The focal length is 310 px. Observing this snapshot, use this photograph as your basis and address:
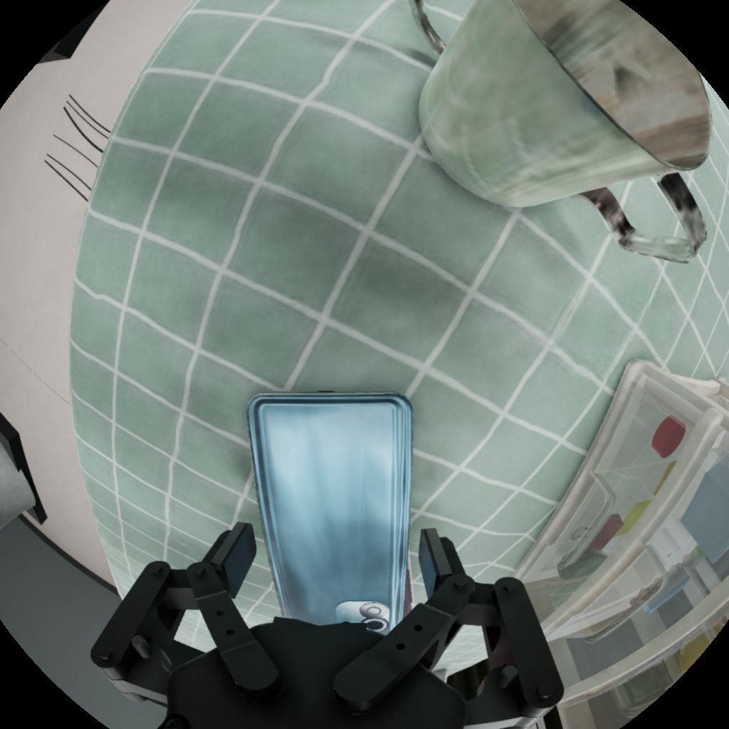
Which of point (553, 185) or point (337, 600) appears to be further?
point (337, 600)

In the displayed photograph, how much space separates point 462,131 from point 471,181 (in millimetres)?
25

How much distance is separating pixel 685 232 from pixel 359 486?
0.154m

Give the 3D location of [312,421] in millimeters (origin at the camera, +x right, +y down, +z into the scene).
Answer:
(-22, 24, 128)

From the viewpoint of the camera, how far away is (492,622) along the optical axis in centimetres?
8.1

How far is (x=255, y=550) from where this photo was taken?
134 mm

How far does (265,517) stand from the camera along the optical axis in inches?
5.29

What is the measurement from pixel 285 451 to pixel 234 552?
0.054m

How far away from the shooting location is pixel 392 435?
0.420 ft

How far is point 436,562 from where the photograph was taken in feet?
0.345

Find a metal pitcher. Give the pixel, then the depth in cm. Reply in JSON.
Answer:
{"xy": [502, 69], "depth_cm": 3.6}

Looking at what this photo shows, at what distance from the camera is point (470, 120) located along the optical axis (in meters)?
0.059

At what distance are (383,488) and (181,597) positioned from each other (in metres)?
0.102

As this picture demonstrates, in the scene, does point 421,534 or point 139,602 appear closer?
point 139,602

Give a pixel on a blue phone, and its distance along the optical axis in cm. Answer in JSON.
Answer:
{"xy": [350, 462], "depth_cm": 13.0}

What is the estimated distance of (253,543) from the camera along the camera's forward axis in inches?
5.25

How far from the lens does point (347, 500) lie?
131 millimetres

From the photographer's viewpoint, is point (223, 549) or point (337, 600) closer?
point (223, 549)

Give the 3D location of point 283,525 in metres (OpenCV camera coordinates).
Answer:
(-0.040, 0.079, 0.133)
